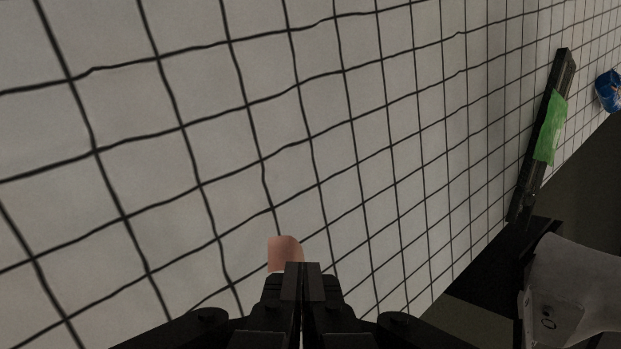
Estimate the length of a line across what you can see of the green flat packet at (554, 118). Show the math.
Real size ≈ 10.0 cm
Edge pixels: (542, 161), (561, 95)
Apparent size = √((561 − 542)² + (161 − 95)²) = 69 px
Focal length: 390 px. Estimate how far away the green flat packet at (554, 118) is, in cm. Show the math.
Depth = focal length × real size / apparent size = 390 × 10.0 / 69 = 56.5 cm
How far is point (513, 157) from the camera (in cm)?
54.2
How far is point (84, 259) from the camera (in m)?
0.205
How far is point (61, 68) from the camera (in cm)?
18.2
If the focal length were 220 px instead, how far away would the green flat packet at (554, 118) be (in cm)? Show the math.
Depth = focal length × real size / apparent size = 220 × 10.0 / 69 = 31.9 cm
